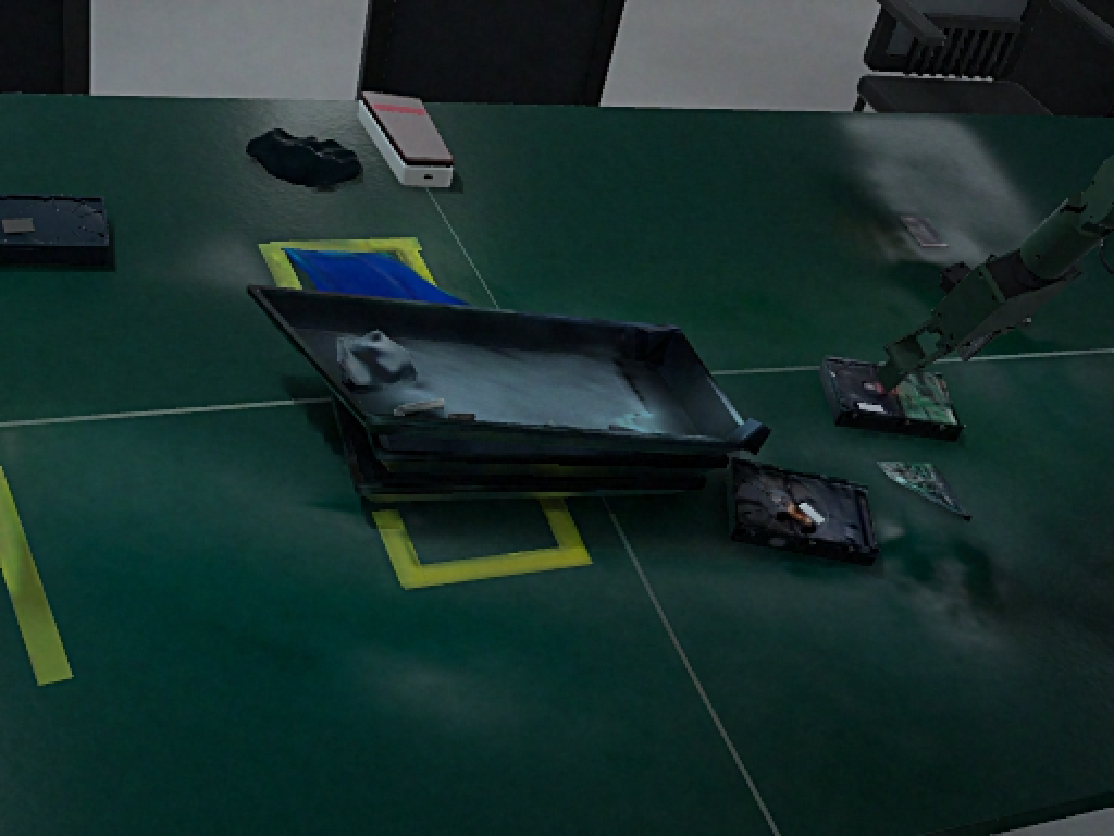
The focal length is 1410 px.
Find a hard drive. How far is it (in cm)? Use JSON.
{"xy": [925, 412], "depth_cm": 158.7}
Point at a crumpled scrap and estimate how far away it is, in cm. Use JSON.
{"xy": [375, 369], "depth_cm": 133.9}
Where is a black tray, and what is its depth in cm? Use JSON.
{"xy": [486, 342], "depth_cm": 144.2}
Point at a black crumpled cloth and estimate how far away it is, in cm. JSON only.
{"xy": [318, 168], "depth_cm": 174.1}
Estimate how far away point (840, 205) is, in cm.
199.1
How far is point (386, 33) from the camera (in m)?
2.37
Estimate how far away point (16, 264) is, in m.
1.49
